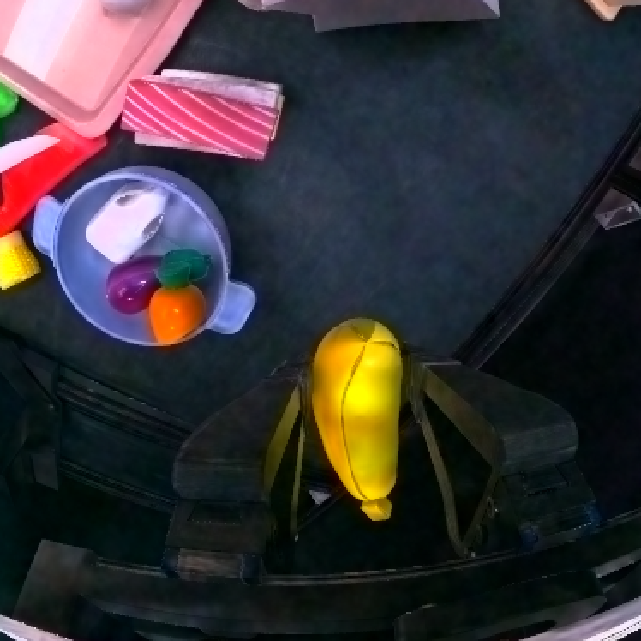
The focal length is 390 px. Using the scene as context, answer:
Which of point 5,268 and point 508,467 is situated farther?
point 5,268

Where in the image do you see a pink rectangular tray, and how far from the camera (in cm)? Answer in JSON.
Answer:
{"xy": [52, 17], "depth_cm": 15.8}

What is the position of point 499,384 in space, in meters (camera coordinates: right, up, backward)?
(0.047, -0.017, -0.094)

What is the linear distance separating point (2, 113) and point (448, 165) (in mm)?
324

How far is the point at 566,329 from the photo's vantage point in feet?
0.83

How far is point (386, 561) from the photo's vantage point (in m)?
0.32

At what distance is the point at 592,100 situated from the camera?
204 millimetres

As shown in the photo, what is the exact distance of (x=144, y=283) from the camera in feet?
0.77

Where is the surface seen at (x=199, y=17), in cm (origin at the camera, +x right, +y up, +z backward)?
(-7.3, 18.3, -17.8)

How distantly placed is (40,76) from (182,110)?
14.6 cm

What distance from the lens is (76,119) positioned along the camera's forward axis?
0.643 feet

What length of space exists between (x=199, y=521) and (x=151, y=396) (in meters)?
0.33

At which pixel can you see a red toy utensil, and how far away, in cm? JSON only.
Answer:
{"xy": [33, 172], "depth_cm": 21.9}

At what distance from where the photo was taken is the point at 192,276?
0.821 ft

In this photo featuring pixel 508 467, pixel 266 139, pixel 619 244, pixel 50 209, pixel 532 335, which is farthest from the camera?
pixel 532 335

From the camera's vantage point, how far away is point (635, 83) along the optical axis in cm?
19.0

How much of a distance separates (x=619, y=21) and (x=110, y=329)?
0.44m

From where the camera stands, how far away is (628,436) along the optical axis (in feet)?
0.58

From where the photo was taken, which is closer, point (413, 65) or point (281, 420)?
point (281, 420)
